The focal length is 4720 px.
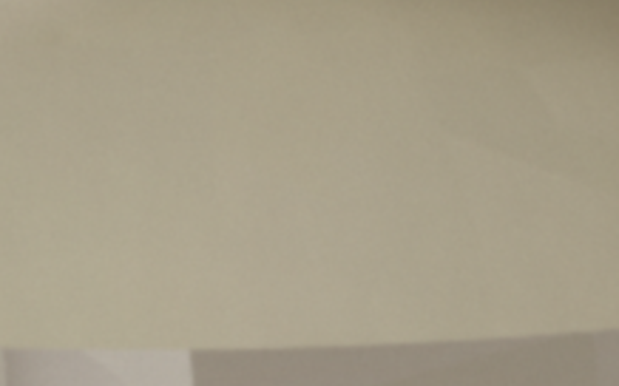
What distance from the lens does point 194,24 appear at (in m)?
0.782

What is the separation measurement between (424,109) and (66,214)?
7.0 centimetres

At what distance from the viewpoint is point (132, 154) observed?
77.8cm

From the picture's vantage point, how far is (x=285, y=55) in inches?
30.23

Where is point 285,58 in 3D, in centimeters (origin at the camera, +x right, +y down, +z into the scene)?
(-0.4, -2.2, 76.7)

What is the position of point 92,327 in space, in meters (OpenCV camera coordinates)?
(-0.036, 0.022, 0.783)

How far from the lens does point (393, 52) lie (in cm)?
75.9

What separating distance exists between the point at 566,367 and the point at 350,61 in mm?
209

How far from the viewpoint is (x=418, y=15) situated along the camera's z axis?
30.05 inches

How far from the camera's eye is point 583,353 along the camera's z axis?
962 millimetres

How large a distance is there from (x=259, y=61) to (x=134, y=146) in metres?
0.026

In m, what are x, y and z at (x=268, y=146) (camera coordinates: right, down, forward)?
(-0.007, -0.008, 0.763)

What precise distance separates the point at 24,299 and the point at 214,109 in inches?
2.02

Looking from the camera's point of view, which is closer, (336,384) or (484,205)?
(484,205)

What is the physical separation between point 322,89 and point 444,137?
0.024 m

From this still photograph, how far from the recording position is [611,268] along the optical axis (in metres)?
0.739

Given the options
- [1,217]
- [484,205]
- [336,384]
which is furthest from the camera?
[336,384]

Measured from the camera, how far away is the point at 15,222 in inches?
31.31

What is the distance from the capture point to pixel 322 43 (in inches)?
30.15

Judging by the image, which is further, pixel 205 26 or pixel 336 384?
pixel 336 384

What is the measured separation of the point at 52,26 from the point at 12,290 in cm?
4.6

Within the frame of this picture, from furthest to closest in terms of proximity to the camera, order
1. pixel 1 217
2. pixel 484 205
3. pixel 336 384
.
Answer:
1. pixel 336 384
2. pixel 1 217
3. pixel 484 205

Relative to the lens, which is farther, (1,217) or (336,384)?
(336,384)
